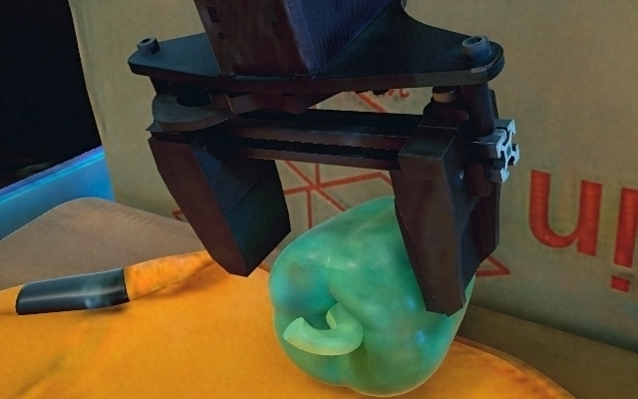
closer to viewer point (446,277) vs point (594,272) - point (446,277)
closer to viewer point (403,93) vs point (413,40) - point (413,40)
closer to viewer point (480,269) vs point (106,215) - point (480,269)
